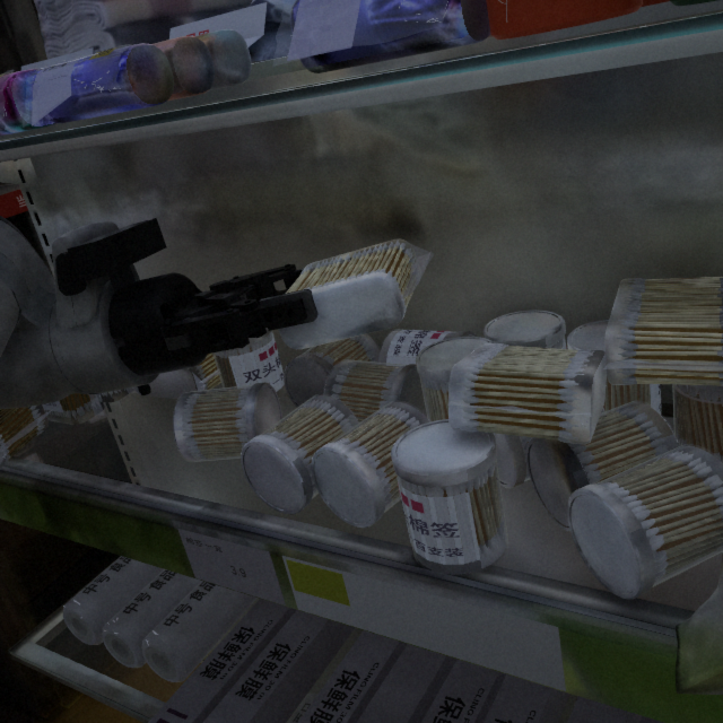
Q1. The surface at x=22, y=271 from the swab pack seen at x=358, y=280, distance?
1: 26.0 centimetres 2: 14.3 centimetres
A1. 1

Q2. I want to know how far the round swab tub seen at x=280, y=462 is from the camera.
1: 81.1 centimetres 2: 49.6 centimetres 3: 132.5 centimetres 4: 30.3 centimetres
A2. 2

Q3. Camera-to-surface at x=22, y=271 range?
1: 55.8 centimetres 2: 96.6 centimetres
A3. 1

